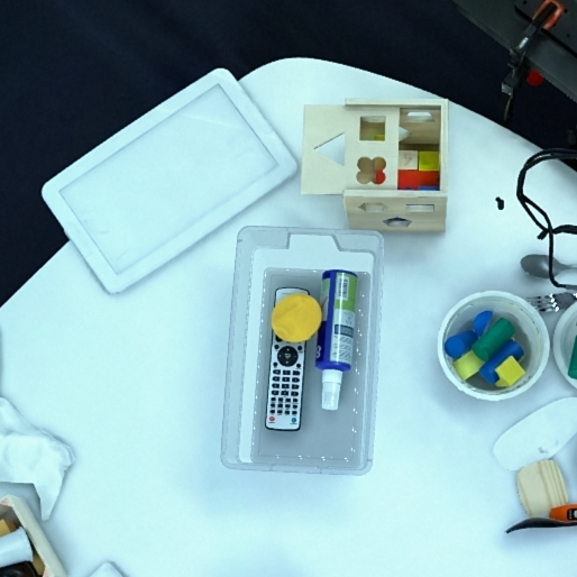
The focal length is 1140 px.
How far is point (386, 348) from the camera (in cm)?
163.5
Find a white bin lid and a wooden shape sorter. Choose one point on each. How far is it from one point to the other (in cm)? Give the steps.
White bin lid: pixel (118, 235), depth ≈ 166.5 cm
Wooden shape sorter: pixel (373, 198), depth ≈ 152.8 cm
Offset in the image plane ≈ 37.4 cm
Depth offset = 166.5 - 152.8 = 13.7 cm
Straight-line distance = √(offset in the image plane² + depth offset²) = √(37.4² + 13.7²) = 39.8 cm
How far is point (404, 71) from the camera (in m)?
2.503
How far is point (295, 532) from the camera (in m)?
1.596
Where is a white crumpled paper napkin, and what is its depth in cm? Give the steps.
Location: (43, 468)
Edge pixels: (5, 481), (41, 430)
Size in pixels = √((41 - 5)² + (481 - 430)²) = 62 px
Physical size ≈ 8.9 cm
Distance = focal length · physical size / size in pixels = 1140 · 8.9 / 62 = 163.6 cm
